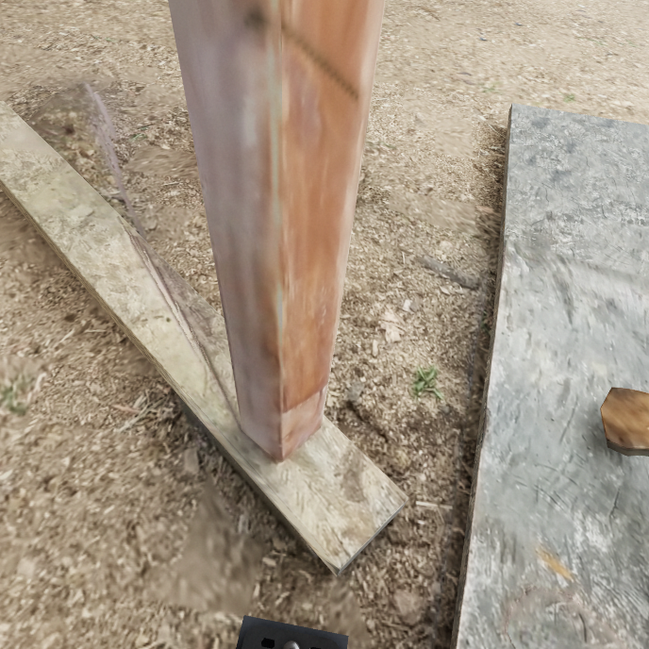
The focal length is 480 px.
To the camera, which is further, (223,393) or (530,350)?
(530,350)

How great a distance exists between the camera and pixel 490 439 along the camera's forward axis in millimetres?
457

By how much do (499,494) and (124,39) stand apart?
110.0cm

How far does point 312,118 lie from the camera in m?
0.182

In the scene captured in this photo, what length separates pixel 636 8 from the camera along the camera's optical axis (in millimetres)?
1355

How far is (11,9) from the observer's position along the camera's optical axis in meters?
1.051

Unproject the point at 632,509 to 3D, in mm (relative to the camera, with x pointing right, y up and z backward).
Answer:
(280, -168, -422)

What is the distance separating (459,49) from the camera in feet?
3.599

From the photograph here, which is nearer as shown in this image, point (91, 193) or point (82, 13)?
point (91, 193)

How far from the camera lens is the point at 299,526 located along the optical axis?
1.321ft

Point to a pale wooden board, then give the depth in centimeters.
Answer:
(334, 474), 42.0 centimeters

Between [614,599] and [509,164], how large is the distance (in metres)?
0.608

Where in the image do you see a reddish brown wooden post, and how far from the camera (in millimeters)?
(283, 250), 223 millimeters

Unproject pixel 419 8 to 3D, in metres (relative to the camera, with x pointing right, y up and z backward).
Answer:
(0.242, 0.805, -1.232)

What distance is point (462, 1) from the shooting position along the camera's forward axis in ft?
4.211

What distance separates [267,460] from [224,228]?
0.250 metres

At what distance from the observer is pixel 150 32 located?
1034mm

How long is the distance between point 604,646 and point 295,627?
9.35 inches

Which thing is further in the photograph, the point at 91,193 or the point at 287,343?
the point at 91,193
